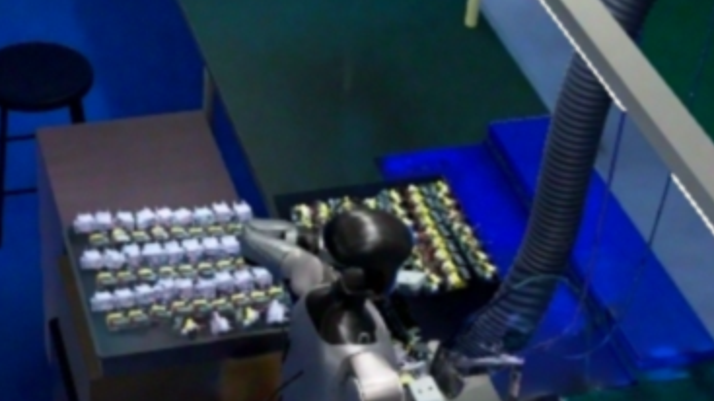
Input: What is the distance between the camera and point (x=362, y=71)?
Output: approximately 4.07 metres
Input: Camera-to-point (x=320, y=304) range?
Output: approximately 2.80 metres
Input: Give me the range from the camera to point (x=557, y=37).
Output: approximately 4.25 metres
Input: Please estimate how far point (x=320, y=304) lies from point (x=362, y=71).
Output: approximately 1.36 metres
